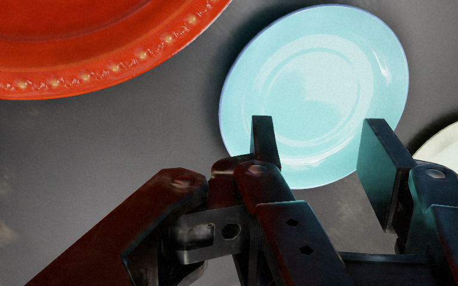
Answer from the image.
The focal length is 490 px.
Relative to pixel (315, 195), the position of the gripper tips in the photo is higher.
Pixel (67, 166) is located 0.131 m from the end effector's fingertips.
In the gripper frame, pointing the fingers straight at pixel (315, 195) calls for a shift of 0.021 m right and 0.078 m down.
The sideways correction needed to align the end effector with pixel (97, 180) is 0.096 m left.
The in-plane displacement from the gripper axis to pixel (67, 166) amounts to 0.109 m left and 0.042 m down.
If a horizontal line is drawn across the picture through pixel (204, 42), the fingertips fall below it.
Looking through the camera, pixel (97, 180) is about 0.251 m away.
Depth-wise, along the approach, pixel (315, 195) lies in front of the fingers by 0.091 m.
